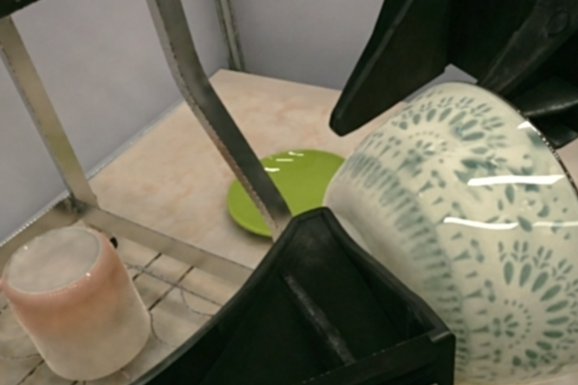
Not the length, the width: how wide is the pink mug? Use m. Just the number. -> 0.117
